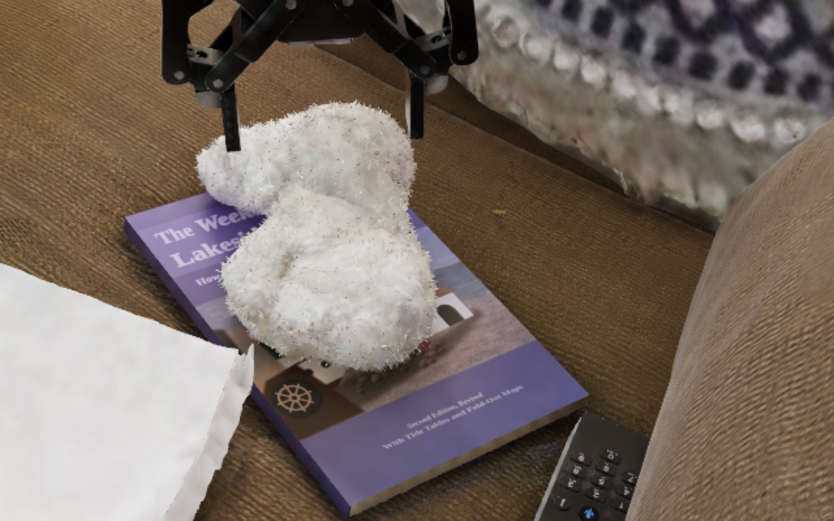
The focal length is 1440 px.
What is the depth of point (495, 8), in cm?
91.4
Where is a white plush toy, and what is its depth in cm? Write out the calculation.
Pixel: (352, 183)
Edges: (221, 263), (409, 224)
Apparent size = √((409 − 221)² + (263 − 224)²) = 192 px
Physical size ≈ 10.0 cm
Distance from the camera = focal length × physical size / apparent size = 1440 × 10.0 / 192 = 75.0 cm
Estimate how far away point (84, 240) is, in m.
0.797
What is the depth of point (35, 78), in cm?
89.0
